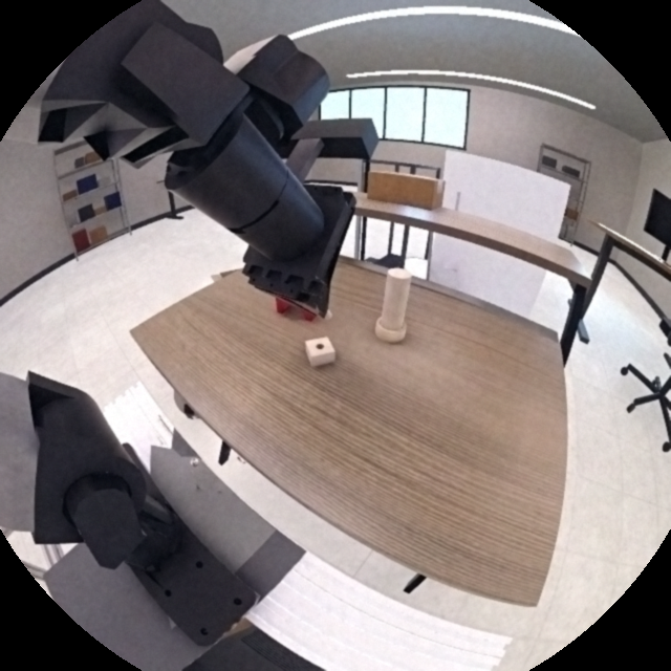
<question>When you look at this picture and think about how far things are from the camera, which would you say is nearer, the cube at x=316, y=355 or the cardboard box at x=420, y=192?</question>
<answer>cube</answer>
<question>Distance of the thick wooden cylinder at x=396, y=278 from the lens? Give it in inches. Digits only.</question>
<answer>11.7</answer>
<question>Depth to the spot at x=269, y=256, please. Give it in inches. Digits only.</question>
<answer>7.3</answer>
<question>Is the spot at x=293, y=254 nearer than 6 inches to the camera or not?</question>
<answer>no</answer>
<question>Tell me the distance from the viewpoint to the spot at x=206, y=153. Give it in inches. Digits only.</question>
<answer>3.6</answer>
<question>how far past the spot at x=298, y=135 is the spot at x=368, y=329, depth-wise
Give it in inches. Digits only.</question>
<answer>7.7</answer>
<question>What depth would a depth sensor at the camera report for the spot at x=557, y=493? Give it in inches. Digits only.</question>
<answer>6.6</answer>
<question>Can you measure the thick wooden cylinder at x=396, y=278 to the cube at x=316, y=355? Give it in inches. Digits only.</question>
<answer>5.1</answer>
